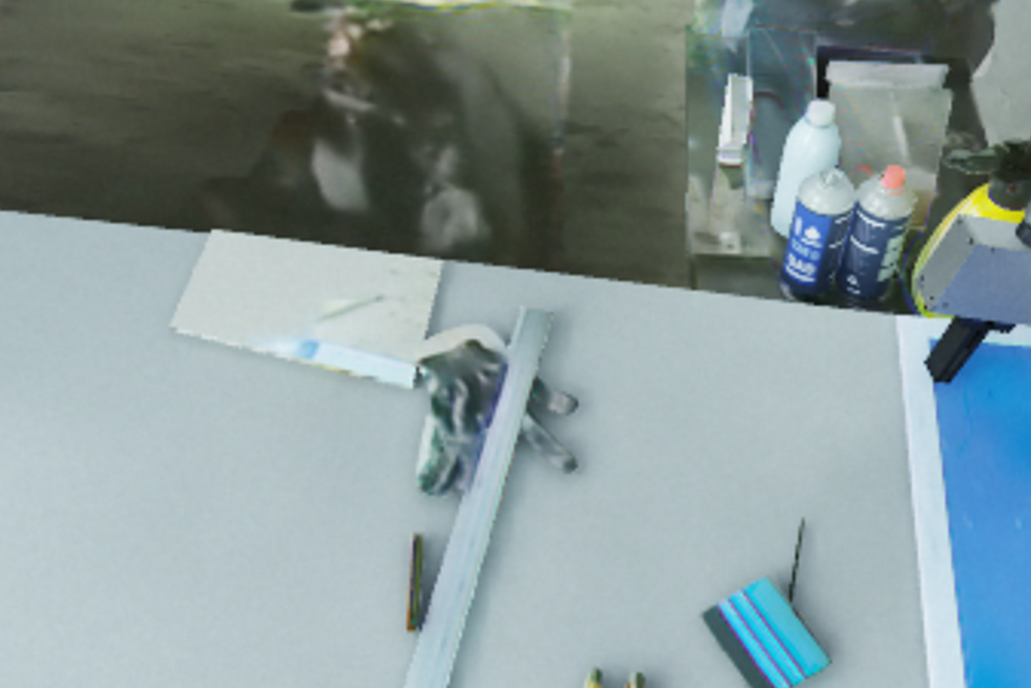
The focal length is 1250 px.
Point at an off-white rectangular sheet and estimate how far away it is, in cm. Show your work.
Location: (334, 288)
Endpoints: (193, 269), (427, 325)
Span in pixels = sqrt((427 - 193)^2 + (325 - 269)^2) = 241 px
Real span: about 26.1 cm
Distance from the camera = focal length * real span / span in pixels = 1250 * 26.1 / 241 = 135.4 cm
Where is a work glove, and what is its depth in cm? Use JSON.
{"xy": [469, 374], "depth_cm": 122.1}
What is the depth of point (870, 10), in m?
1.785
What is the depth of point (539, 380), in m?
1.228
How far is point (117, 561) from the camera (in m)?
1.109
